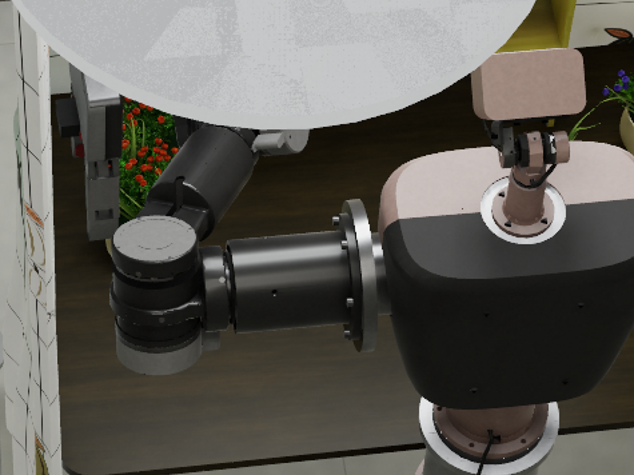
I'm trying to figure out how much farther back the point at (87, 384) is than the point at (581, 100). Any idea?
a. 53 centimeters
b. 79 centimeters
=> b.
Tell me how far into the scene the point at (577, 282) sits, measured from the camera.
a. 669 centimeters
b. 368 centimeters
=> b.
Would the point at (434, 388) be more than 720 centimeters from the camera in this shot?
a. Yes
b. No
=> b.
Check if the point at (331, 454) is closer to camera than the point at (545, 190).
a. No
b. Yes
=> a.
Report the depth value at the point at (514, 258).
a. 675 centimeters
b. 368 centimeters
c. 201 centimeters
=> b.
